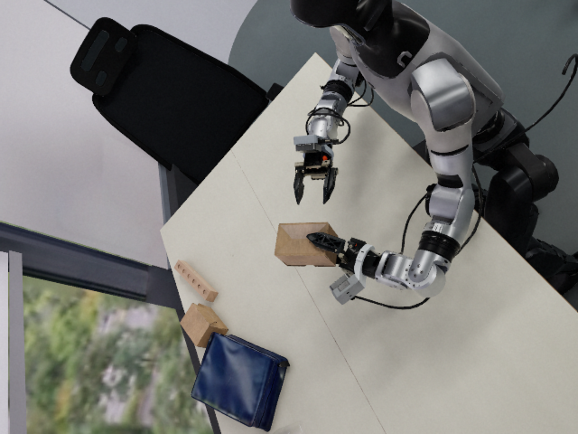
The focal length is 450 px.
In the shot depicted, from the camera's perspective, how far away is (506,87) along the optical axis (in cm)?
175.8

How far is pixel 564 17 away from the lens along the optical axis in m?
1.699

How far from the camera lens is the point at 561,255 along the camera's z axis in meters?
1.224

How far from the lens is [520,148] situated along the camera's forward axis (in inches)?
37.08

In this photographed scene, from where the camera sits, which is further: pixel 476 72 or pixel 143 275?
pixel 143 275

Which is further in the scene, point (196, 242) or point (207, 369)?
point (196, 242)

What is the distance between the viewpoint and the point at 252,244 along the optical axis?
1238 millimetres

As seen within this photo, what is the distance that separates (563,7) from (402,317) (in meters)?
1.526

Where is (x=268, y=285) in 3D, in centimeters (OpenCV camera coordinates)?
(-5.2, 17.4, 115.0)

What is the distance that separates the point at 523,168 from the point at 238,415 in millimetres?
799

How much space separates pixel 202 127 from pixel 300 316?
138.8cm

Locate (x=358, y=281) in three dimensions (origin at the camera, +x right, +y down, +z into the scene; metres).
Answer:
(0.121, 0.113, 0.789)

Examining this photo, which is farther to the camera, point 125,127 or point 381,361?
point 125,127

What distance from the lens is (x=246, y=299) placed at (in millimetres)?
1185

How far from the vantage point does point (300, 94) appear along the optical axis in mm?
1316

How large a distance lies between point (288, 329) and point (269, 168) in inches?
18.43

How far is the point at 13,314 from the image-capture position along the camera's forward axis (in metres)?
1.217
